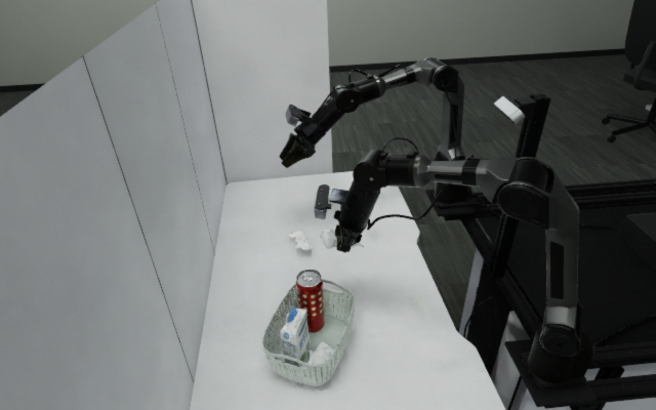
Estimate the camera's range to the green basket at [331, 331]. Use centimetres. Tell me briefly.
96.5 cm or so.
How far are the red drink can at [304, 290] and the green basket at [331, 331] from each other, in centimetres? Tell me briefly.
approx 14.8 cm
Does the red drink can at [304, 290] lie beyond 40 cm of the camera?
yes
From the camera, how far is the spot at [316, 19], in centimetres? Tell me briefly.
Approximately 127.8 cm.
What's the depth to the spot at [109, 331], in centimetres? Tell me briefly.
Maybe 52.4 cm.
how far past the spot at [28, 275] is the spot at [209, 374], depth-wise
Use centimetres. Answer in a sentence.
It's 50.8 cm farther away.
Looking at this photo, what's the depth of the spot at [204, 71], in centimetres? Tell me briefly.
Approximately 131.9 cm.
